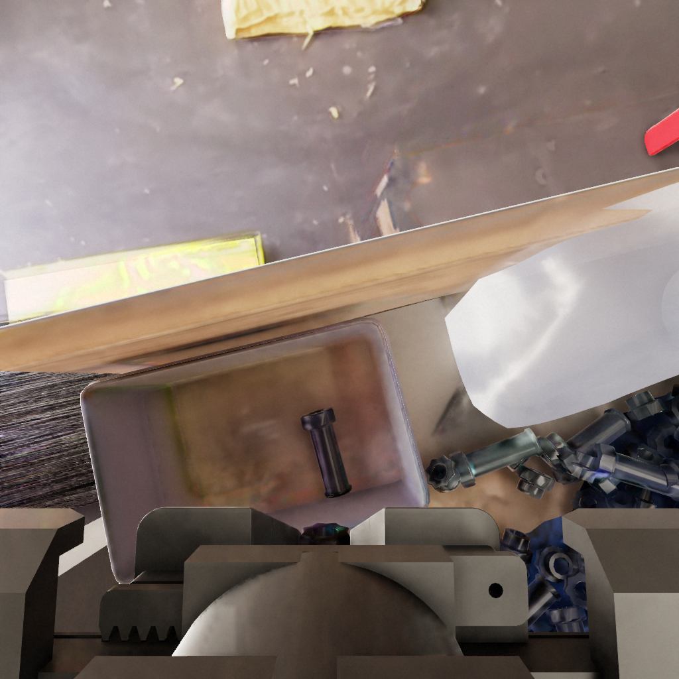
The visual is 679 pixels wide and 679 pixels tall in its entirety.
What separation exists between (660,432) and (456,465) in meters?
0.11

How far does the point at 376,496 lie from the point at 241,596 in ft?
0.60

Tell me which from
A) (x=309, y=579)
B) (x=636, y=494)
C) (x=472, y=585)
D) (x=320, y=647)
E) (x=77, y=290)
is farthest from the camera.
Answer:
(x=77, y=290)

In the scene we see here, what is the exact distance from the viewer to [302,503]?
267 millimetres

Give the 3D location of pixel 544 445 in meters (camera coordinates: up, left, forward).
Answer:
(-0.057, -0.109, 0.253)

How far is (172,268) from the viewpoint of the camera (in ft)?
3.47

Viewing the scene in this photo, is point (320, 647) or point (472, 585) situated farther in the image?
point (472, 585)

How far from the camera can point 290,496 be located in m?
0.27

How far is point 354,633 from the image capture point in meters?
0.06

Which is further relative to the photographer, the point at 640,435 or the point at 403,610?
the point at 640,435

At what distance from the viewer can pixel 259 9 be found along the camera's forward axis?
3.513 ft

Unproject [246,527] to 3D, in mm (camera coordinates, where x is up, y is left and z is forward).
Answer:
(-47, 23, 119)

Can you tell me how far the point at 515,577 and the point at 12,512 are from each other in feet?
0.38

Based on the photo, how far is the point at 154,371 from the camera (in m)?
0.22

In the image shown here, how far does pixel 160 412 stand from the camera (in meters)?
0.27

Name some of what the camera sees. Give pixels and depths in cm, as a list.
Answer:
- red slab [659,135]: 105.8 cm

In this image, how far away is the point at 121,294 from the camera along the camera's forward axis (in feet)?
3.48

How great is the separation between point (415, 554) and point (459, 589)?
20mm
